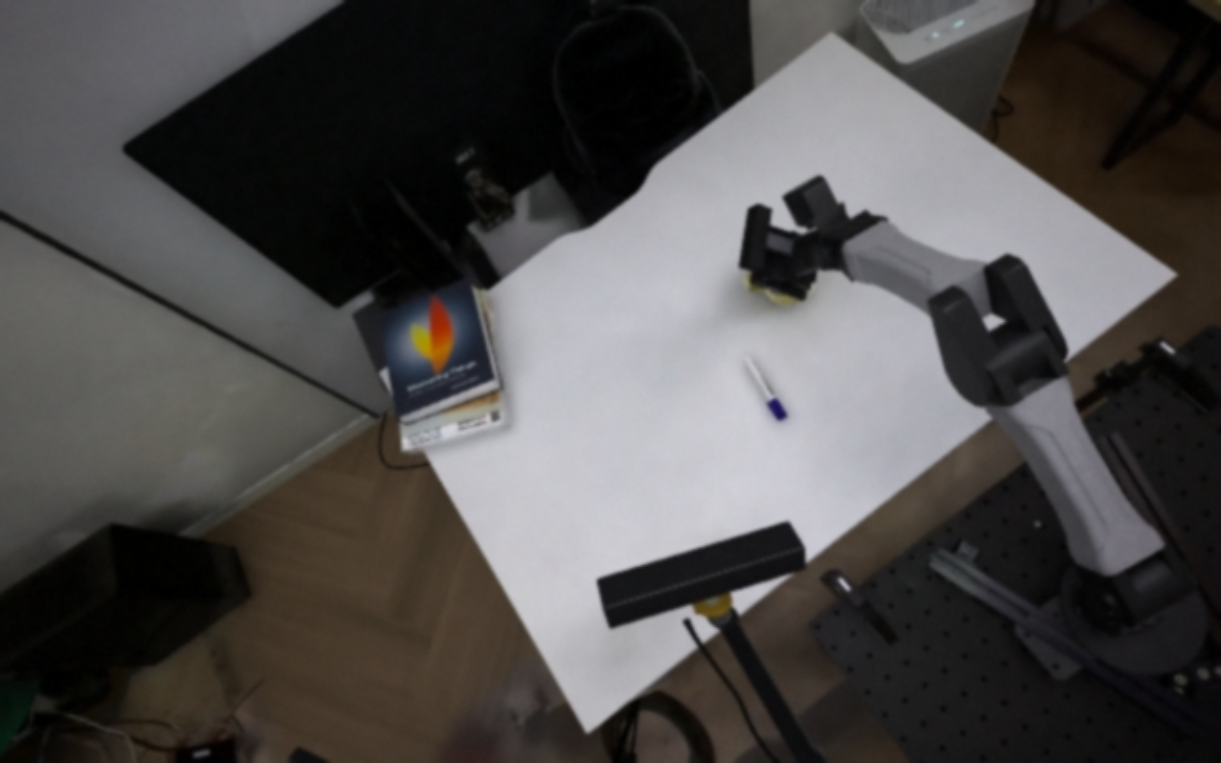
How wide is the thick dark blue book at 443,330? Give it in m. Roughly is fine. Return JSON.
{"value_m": 0.2}
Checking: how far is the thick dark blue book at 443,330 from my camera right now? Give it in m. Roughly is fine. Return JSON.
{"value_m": 1.3}
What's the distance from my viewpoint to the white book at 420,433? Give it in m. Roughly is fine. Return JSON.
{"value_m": 1.2}
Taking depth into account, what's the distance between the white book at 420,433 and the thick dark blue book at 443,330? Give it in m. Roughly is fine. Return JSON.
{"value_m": 0.2}
